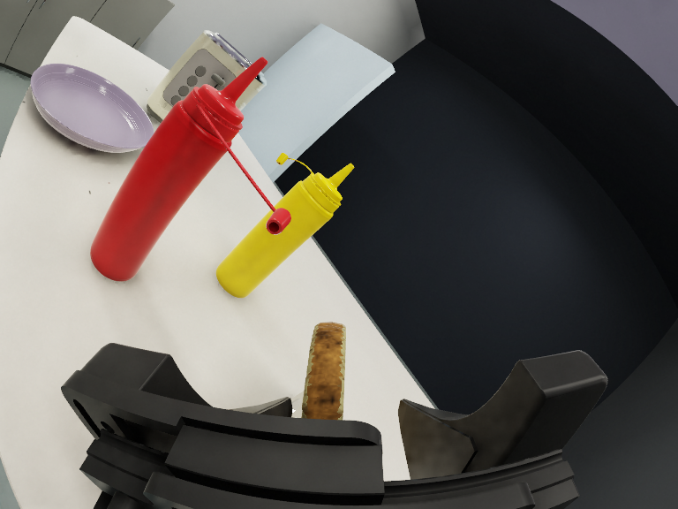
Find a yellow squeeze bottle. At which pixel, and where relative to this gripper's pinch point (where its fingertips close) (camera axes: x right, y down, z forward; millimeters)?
(246, 274), offset (-95, -62, 138)

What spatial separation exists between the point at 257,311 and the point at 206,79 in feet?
1.220

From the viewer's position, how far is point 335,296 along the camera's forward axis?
21.05 inches

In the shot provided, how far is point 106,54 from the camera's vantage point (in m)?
0.381

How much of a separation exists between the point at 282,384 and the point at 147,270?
0.162 meters

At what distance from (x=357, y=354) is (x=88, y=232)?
0.388 meters

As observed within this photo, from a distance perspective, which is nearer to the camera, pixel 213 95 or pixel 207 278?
pixel 213 95

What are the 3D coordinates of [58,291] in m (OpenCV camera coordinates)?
(-0.184, 0.024, 0.130)

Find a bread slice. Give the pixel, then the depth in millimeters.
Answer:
(331, 366), 146 millimeters

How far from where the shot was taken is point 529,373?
43mm

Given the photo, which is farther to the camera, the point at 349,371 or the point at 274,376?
the point at 349,371

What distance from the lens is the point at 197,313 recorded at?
0.777ft

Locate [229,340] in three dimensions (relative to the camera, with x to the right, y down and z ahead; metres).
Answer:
(-0.100, 0.078, 0.247)

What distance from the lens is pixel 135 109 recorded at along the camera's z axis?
32.5cm

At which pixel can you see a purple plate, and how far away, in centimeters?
[87, 94], 26.1 centimeters

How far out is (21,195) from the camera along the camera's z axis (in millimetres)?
128

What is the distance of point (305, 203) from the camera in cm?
25.9

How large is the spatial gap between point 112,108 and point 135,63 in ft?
1.165

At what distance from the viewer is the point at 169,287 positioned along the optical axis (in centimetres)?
22.8

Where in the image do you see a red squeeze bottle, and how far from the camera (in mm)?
(193, 154), 147 mm

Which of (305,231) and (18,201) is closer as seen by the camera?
(18,201)
